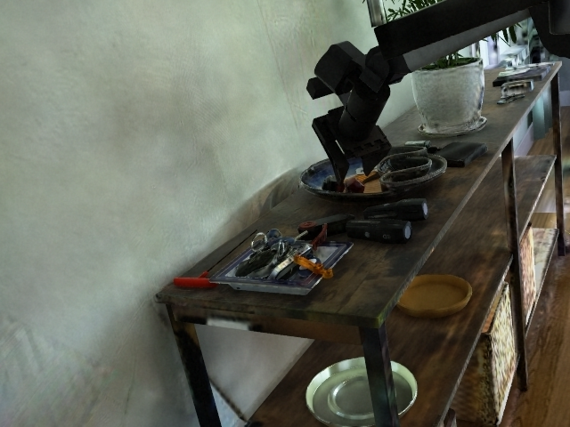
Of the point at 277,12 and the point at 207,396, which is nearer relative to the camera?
the point at 207,396

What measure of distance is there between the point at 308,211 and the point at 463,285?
0.492 metres

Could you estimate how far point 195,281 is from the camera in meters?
0.876

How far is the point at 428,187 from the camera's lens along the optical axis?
1.110m

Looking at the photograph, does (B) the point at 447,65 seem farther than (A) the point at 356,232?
Yes

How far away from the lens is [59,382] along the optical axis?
2.494ft

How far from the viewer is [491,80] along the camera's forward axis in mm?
2027

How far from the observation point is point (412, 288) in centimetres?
143.5

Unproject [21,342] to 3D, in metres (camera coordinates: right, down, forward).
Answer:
(-0.316, 0.154, 0.714)

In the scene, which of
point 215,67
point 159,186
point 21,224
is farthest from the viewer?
point 215,67

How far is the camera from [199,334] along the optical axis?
39.29 inches

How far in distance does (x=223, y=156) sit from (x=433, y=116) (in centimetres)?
60.7

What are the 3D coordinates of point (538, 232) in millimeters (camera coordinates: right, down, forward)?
(984, 74, 2311)

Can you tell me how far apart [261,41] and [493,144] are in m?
0.551

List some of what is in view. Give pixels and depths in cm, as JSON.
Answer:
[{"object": "round plate", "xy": [403, 155], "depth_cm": 115.8}, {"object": "wallet", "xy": [451, 153], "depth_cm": 121.4}, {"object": "black torch", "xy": [397, 227], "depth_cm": 87.9}]

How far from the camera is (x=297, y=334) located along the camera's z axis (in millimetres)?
777

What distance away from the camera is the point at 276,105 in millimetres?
1201

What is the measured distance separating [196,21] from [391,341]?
2.444ft
